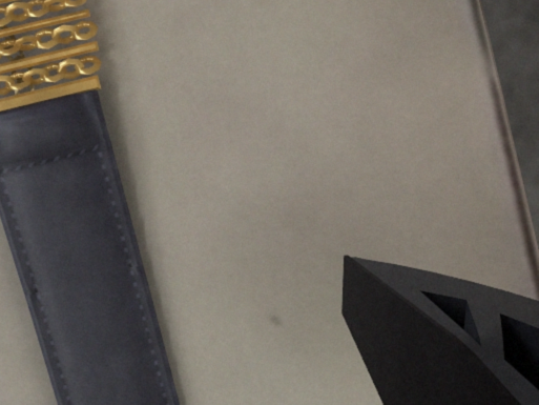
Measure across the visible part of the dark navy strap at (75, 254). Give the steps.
Actual size ~ 3.3 cm
Endpoints: (17, 269), (136, 239)
Size in the image = sqrt((136 - 17)**2 + (269 - 239)**2) = 123 px
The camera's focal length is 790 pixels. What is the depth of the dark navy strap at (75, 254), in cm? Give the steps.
Distance = focal length * actual size / size in the image = 790 * 3.3 / 123 = 21.2 cm
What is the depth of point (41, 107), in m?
0.200
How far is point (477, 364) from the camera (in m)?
0.080
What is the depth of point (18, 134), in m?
0.200
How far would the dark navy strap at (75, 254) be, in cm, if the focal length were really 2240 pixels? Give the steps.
Distance = focal length * actual size / size in the image = 2240 * 3.3 / 123 = 60.1 cm
